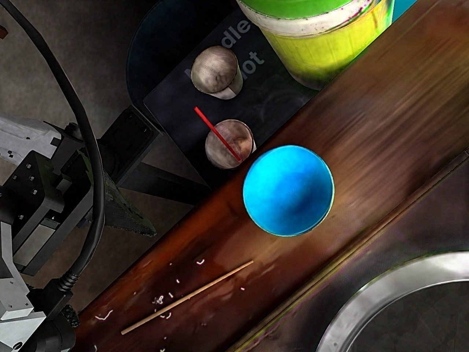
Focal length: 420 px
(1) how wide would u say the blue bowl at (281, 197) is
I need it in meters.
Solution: Just about 0.121 meters.
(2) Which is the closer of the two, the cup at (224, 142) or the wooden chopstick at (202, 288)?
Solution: The wooden chopstick is closer to the camera.
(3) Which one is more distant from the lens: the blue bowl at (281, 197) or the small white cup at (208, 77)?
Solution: The small white cup sits farther back.
